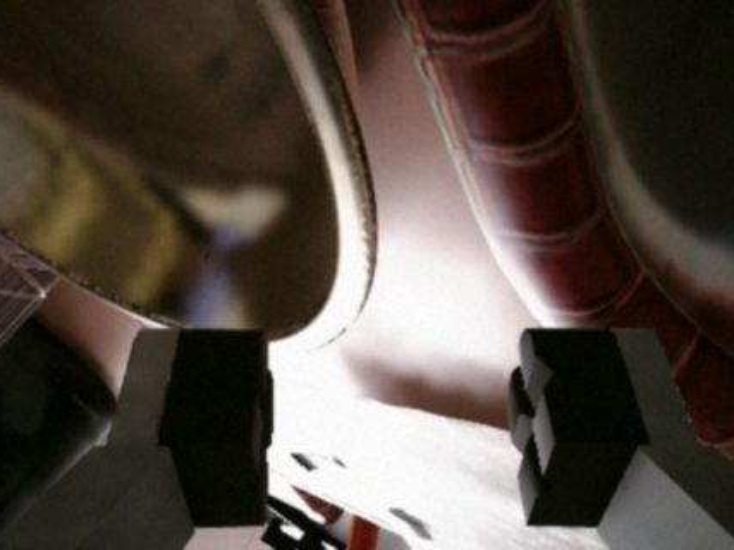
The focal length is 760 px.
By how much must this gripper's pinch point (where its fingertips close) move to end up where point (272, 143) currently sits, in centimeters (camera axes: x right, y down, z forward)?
(-2.2, -3.6, 5.5)

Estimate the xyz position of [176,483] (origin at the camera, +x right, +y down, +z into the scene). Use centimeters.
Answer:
(-2.0, 2.2, 7.9)

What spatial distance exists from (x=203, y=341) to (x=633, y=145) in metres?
0.090

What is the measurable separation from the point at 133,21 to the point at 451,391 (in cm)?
11.8

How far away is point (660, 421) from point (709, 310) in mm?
83

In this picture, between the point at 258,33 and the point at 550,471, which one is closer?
the point at 550,471

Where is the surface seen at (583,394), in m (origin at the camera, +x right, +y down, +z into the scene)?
(0.023, 0.013, 0.080)

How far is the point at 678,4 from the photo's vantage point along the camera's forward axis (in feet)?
0.446

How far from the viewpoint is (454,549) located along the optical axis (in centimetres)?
28.7

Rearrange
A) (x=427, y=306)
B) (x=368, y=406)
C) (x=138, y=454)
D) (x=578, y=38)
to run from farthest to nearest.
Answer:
(x=368, y=406) > (x=427, y=306) > (x=578, y=38) > (x=138, y=454)

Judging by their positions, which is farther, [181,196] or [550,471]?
[181,196]

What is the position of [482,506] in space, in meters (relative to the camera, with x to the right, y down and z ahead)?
(0.035, 0.071, 0.235)

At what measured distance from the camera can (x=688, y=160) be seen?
150mm

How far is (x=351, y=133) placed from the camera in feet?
0.266

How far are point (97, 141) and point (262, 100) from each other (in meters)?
0.062

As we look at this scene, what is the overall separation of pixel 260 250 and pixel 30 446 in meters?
0.315

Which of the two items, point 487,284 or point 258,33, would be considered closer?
point 258,33

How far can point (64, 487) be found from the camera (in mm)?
71

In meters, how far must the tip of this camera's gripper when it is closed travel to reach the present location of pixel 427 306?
0.078

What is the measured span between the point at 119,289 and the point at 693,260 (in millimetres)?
126

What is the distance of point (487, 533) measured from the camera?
254 mm

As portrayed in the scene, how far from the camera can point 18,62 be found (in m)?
0.179

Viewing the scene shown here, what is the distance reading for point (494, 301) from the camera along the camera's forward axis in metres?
0.156

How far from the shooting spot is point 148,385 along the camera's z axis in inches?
3.15

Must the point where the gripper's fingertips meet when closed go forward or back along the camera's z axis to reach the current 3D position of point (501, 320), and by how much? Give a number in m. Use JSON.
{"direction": "forward", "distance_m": 0.065}

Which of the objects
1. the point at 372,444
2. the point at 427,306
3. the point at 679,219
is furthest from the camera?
the point at 372,444

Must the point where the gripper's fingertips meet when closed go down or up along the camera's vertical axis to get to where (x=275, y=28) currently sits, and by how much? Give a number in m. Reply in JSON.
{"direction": "up", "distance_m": 0.034}
